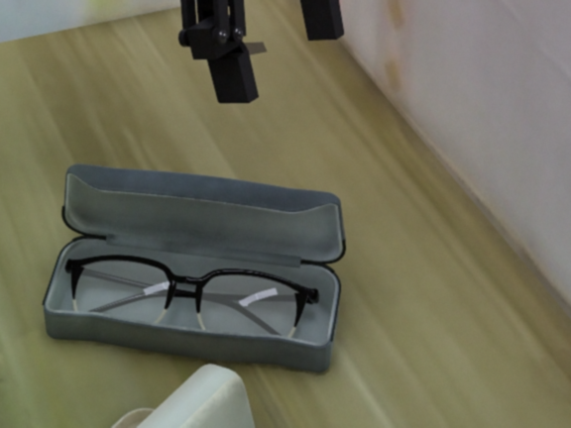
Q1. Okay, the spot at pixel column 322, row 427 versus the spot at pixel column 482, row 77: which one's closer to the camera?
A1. the spot at pixel column 322, row 427

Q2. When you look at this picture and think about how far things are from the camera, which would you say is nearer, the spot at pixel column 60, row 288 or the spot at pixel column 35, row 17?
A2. the spot at pixel column 60, row 288

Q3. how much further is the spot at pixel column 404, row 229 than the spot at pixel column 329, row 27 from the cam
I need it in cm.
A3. about 25 centimeters

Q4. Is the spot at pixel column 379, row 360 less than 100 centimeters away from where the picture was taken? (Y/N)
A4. Y

